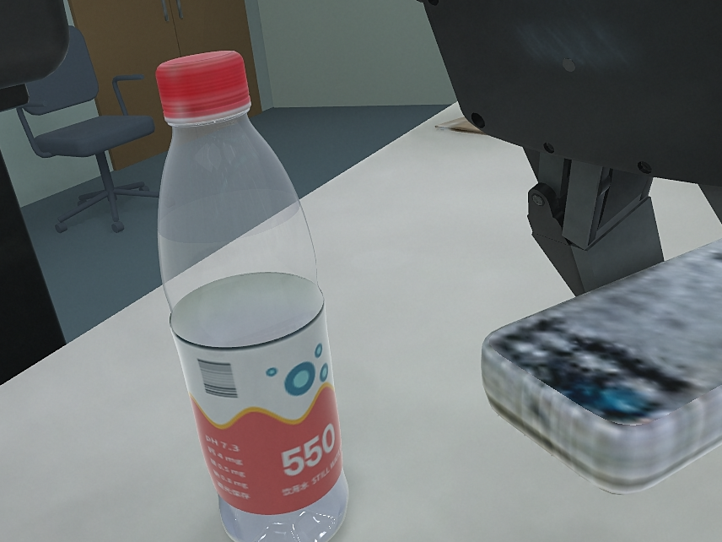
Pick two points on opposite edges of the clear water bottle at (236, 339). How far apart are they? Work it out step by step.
Physical size ≈ 6.1 cm
Opposite edges: (178, 351), (326, 323)
Apparent size = √((326 − 178)² + (351 − 323)²) = 151 px
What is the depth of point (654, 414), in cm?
13.6
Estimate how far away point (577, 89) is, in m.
0.125
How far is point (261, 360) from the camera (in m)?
0.236
